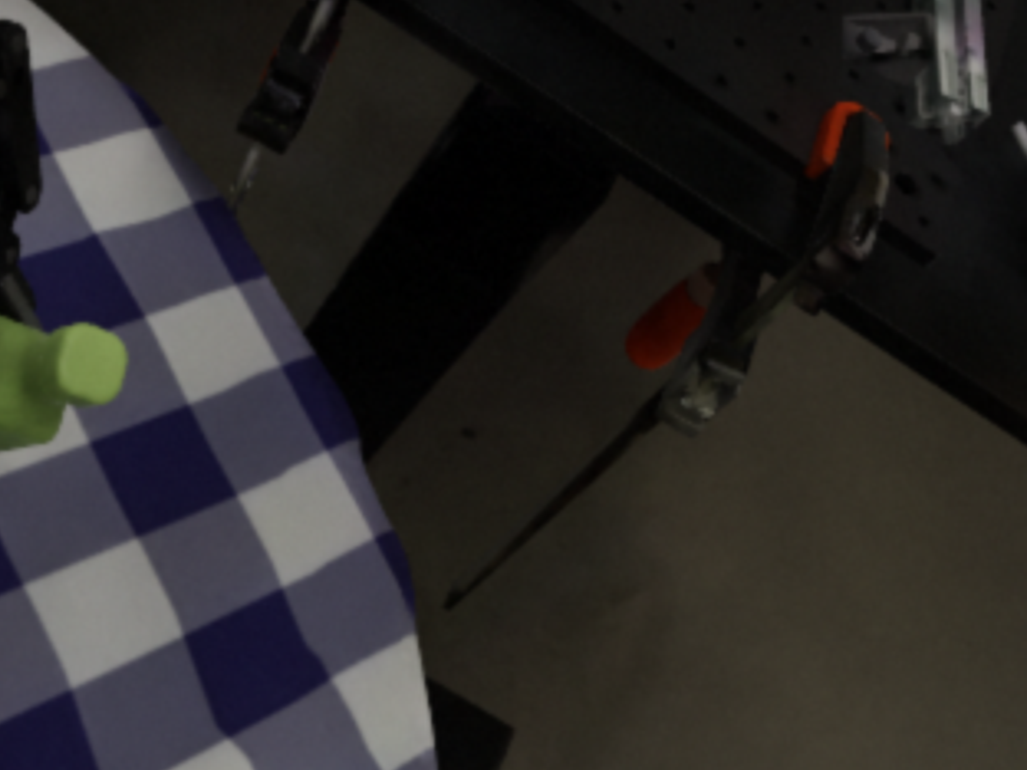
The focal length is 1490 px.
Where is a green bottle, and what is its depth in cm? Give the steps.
Location: (14, 380)
Opposite edges: (22, 322), (46, 443)
Apparent size = √((46 − 22)² + (443 − 322)²) = 123 px
Real size ≈ 3.7 cm
Depth = focal length × real size / apparent size = 1490 × 3.7 / 123 = 44.8 cm
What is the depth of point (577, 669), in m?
1.453
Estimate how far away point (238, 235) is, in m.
0.640
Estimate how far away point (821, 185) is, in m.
0.597
